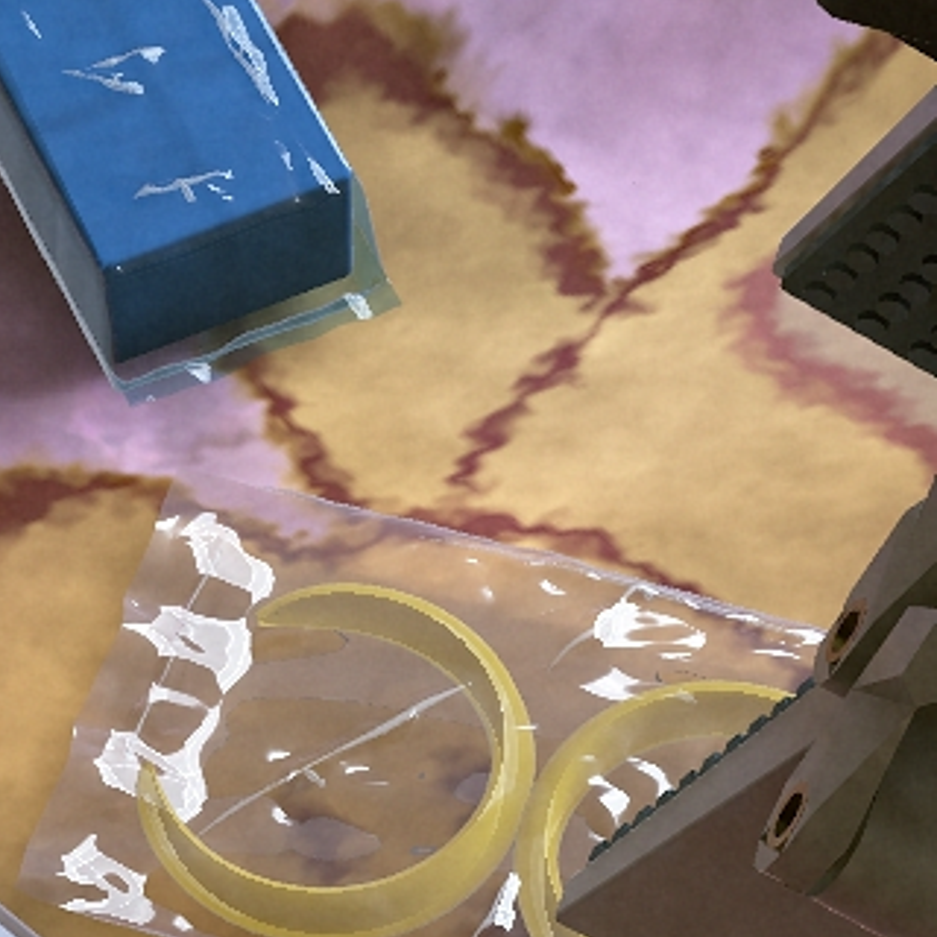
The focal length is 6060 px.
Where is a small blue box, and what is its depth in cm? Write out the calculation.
Location: (174, 206)
Edges: (23, 222), (298, 77)
Apparent size = sqrt((298 - 23)^2 + (222 - 77)^2) = 311 px
True size: about 3.3 cm
Distance = focal length * true size / apparent size = 6060 * 3.3 / 311 = 64.3 cm
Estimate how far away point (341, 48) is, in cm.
66.3
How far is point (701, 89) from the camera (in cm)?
66.0
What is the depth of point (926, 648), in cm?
46.9
